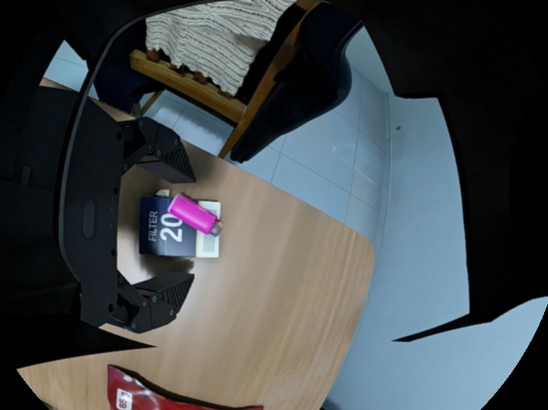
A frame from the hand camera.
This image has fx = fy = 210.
<question>the wooden chair seen at x=153, y=70 vs the pink lighter seen at x=183, y=213, which is further away</question>
<answer>the wooden chair</answer>
<question>Which of pixel x=283, y=237 and pixel x=359, y=295 is at the greater distance from the camera?</question>
<answer>pixel x=359, y=295</answer>
<question>What's the distance to pixel x=390, y=2 from the camera position? Answer in centimetres.</question>
<answer>approximately 1.4 cm</answer>
<question>Tell me the distance between the camera and pixel x=397, y=70. Answer in centimetres.</question>
<answer>approximately 1.8 cm</answer>
